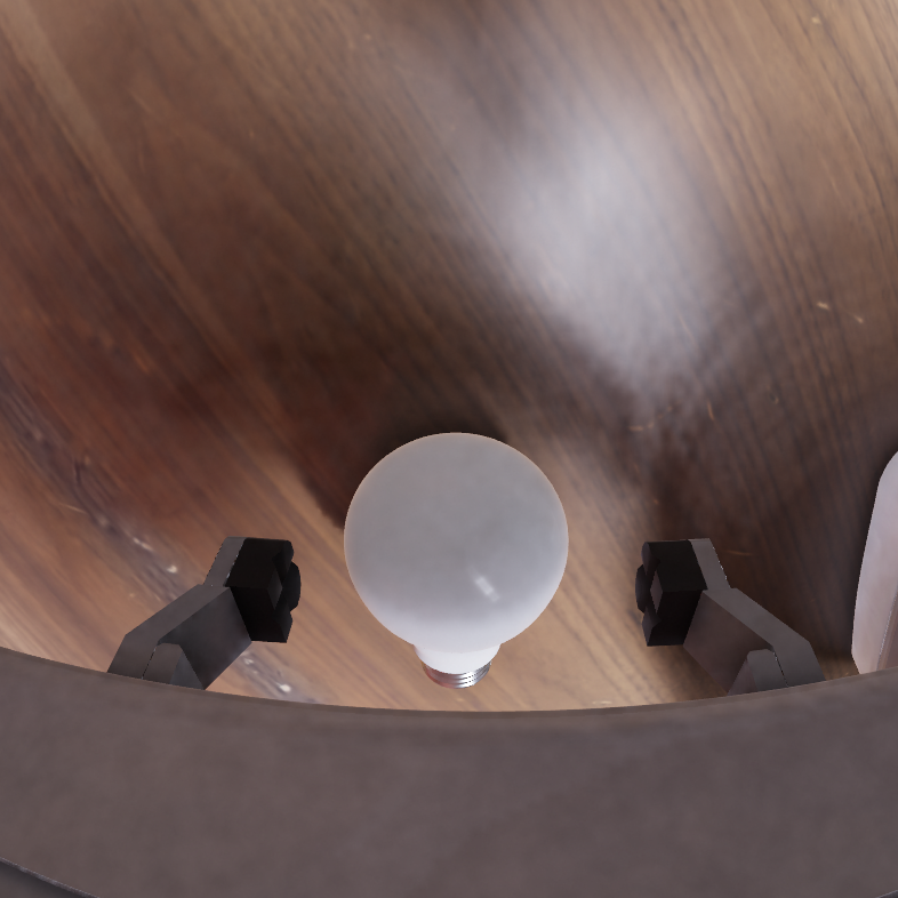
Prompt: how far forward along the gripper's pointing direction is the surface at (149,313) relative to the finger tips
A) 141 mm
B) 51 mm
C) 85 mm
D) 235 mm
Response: B

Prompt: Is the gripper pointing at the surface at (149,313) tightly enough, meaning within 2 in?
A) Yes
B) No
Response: B

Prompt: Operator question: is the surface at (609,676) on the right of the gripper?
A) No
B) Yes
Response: B

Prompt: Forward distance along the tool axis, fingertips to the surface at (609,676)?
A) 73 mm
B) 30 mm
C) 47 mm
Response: C

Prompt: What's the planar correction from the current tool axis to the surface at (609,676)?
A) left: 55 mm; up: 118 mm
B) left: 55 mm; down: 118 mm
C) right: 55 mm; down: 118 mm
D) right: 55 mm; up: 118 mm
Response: C

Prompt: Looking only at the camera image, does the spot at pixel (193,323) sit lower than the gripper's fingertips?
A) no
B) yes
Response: A

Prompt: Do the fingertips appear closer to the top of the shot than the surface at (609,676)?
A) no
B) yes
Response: B

